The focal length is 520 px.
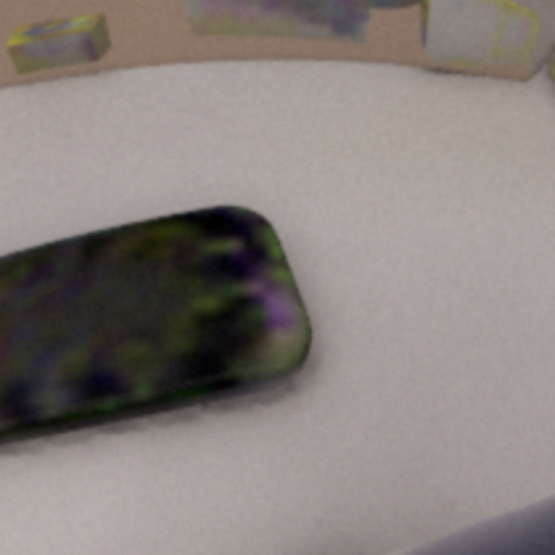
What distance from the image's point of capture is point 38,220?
128mm

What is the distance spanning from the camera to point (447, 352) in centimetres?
11.6

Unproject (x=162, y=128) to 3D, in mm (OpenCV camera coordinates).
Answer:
(-32, -45, 151)

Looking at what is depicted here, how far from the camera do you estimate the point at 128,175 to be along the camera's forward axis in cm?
13.8

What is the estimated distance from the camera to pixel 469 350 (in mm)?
117

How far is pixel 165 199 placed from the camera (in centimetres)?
13.4

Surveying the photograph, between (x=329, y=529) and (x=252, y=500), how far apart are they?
0.053 feet

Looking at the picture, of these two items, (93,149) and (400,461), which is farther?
(93,149)

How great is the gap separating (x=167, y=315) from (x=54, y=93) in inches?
4.17

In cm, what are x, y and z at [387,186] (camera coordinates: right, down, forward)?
(3.1, -2.6, 14.3)

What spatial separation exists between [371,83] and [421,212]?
2.30 inches

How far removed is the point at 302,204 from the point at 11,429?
0.089 m

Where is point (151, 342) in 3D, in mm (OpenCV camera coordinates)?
(-24, 12, 99)

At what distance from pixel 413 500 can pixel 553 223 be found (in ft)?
0.314

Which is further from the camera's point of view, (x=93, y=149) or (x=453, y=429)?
(x=93, y=149)

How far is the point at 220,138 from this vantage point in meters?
0.149

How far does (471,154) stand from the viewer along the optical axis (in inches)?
6.14

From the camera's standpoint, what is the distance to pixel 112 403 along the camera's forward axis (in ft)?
0.297

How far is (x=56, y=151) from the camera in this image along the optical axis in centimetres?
14.3

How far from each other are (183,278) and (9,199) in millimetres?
64
